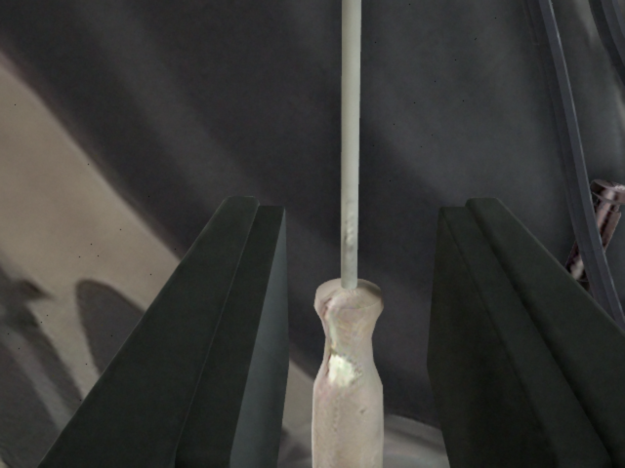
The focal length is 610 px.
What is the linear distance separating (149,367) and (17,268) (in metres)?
0.091

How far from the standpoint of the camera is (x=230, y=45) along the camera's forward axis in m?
0.103

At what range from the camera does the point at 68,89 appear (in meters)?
0.105

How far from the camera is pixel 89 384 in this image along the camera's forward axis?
5.07 inches

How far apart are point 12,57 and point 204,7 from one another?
0.111ft

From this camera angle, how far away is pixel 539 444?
3.5cm

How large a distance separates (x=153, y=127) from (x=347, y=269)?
0.141 feet

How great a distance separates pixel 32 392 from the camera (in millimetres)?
129

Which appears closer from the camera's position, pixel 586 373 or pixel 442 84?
pixel 586 373

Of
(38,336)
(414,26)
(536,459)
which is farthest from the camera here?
(38,336)

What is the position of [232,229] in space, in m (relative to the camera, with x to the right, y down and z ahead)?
(-0.008, 0.000, 0.061)

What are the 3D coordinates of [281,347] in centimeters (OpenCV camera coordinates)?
(-0.3, 1.3, 6.7)

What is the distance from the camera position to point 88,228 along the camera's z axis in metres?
0.115

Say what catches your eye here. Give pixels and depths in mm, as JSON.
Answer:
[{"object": "dark grey cable", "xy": [581, 203], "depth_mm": 104}]

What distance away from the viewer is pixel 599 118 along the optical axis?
4.36 inches

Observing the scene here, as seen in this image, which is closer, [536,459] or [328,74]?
[536,459]

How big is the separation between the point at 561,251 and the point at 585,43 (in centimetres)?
4.0

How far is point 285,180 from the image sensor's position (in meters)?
0.113
